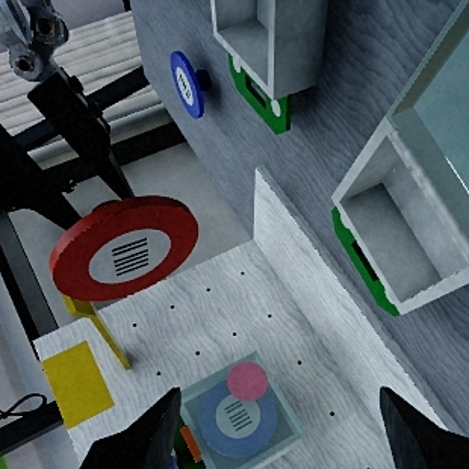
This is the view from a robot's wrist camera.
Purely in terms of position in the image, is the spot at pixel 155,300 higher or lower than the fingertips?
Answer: higher
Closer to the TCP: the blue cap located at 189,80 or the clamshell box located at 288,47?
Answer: the clamshell box
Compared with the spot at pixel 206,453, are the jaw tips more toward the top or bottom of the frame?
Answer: top
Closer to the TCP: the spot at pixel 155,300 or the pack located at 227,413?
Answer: the pack located at 227,413
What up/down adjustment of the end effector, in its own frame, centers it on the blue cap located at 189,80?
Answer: up: 111 mm
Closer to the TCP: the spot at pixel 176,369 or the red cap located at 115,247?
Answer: the red cap located at 115,247
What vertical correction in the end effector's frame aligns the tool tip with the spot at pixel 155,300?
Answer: down: 92 mm
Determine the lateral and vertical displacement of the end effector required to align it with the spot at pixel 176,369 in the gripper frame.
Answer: left: 90 mm / down: 142 mm
